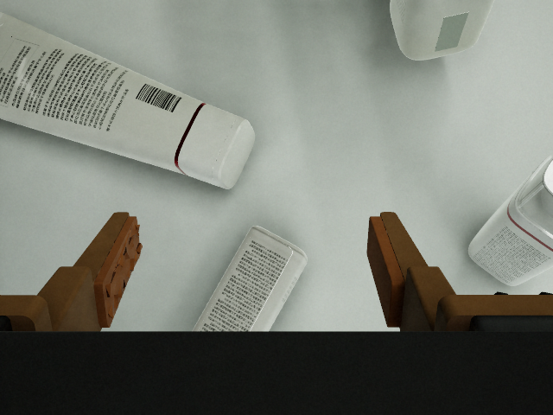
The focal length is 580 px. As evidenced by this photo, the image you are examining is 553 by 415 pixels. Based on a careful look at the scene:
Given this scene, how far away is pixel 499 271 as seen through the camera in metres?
0.260

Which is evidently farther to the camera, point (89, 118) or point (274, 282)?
point (89, 118)

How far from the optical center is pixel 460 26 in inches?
9.83

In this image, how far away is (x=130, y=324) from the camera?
0.978 feet

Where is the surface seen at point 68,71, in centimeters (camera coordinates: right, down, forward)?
(-11.1, -7.3, 31.1)

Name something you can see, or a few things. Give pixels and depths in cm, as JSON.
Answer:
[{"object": "white cosmetic bottle", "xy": [275, 262], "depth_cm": 26.4}, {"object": "white squeeze tube", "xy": [72, 104], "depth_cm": 30.4}]

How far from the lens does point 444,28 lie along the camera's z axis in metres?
0.249

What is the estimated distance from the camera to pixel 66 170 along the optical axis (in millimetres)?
326

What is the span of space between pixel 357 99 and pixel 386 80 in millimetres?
19

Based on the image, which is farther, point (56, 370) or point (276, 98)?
point (276, 98)

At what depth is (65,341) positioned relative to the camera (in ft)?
0.277

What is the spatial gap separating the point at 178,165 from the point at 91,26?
0.122m

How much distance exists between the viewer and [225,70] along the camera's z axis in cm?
32.7

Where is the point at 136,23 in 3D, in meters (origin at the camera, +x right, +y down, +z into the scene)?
(-0.083, -0.108, 0.343)

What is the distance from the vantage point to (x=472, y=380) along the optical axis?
0.252ft

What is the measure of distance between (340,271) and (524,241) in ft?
0.327

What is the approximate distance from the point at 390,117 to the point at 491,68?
58mm

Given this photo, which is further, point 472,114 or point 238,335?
point 472,114
